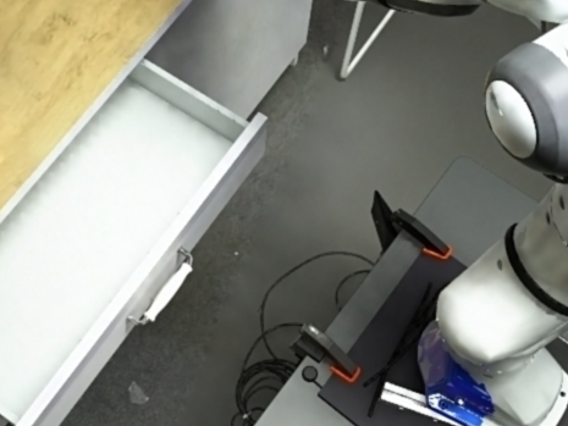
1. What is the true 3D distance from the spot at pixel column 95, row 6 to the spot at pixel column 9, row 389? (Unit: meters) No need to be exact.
~0.6 m
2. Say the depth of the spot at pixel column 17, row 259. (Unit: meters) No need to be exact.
~1.4 m
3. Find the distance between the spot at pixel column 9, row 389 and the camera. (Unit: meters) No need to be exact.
~1.3 m
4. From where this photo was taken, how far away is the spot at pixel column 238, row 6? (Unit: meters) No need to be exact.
~1.8 m
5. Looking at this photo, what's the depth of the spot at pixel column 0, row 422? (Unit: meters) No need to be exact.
~1.9 m
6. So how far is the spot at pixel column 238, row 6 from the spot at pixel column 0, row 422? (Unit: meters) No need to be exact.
~1.0 m
